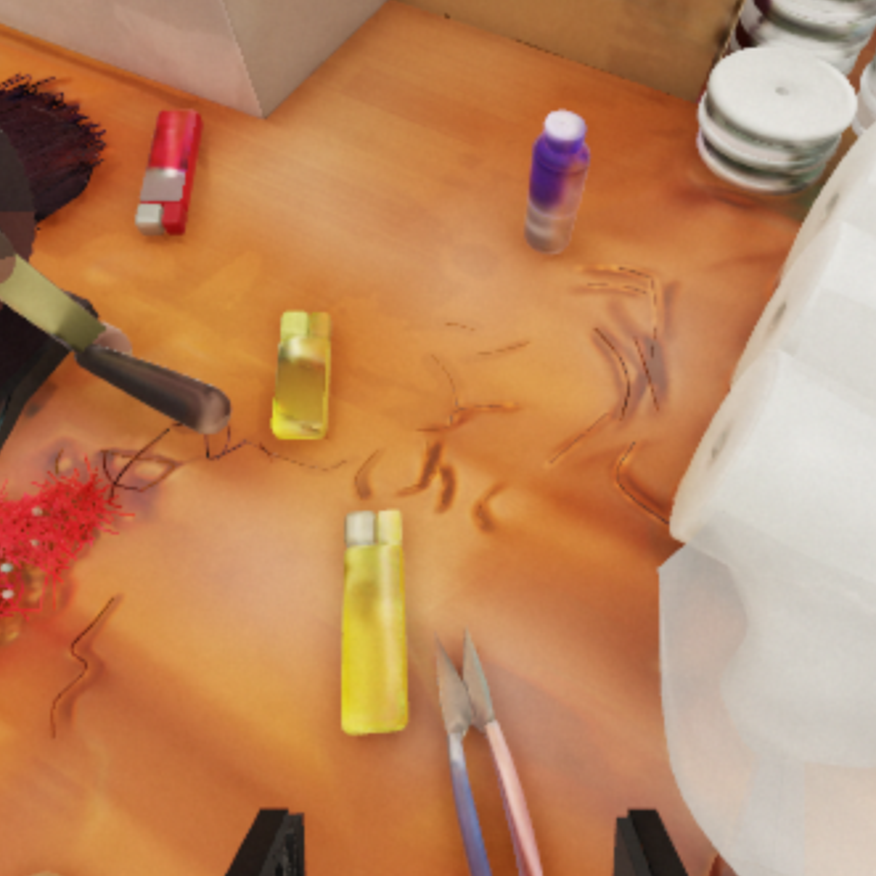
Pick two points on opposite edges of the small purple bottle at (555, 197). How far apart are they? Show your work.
Real span ≈ 4.4 cm
Edge pixels: (548, 253), (561, 155)
Span in pixels = √((561 - 548)² + (253 - 155)²) = 99 px
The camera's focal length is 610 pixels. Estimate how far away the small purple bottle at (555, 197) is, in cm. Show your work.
Depth = focal length · real span / span in pixels = 610 · 4.4 / 99 = 27.1 cm
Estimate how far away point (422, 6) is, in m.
0.36
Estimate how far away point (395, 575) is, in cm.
21.4
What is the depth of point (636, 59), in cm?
32.9
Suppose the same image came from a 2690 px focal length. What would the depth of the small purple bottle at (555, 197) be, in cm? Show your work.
Depth = focal length · real span / span in pixels = 2690 · 4.4 / 99 = 119.6 cm
